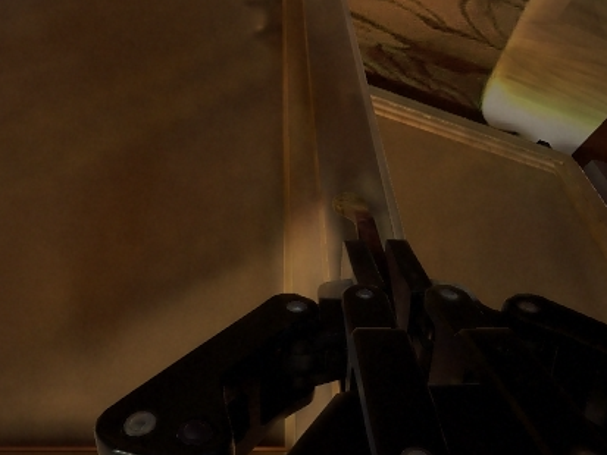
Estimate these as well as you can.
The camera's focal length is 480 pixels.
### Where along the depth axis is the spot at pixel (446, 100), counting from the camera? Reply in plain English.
Depth: 31.3 in.

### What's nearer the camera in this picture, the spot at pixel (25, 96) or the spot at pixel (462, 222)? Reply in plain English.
The spot at pixel (25, 96) is in front.

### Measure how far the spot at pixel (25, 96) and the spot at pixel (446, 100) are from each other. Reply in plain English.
About 26.1 in, straight-line.

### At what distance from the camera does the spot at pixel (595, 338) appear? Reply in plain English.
Roughly 4.2 in from the viewpoint.

